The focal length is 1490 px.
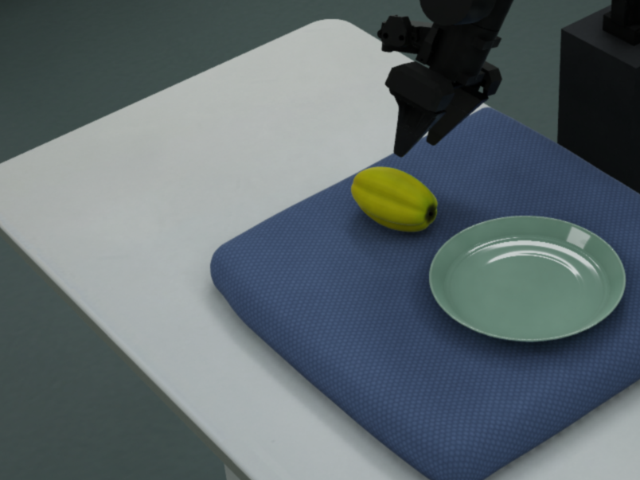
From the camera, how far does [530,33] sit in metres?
3.455

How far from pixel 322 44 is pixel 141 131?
11.85 inches

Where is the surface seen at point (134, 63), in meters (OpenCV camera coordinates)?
(-0.435, -0.413, 3.479)

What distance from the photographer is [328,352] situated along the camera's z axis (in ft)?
4.910

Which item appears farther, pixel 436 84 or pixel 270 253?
pixel 270 253

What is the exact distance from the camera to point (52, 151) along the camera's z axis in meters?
1.897

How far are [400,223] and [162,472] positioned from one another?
0.997 metres

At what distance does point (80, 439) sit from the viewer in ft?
8.279

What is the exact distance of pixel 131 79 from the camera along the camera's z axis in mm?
3424

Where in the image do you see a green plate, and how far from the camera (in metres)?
(544, 271), 1.558 metres

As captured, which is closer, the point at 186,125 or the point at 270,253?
the point at 270,253

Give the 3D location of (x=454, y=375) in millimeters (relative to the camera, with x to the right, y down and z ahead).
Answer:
(131, 132, 1451)

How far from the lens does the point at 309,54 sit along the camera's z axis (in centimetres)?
203.9

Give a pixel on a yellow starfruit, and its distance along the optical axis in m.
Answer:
(412, 210), 1.593 m

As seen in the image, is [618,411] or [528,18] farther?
[528,18]

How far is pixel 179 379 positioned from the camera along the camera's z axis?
5.078ft

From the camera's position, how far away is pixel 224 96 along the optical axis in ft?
6.464

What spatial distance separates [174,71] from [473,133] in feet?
5.780

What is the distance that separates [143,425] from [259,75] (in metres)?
0.789
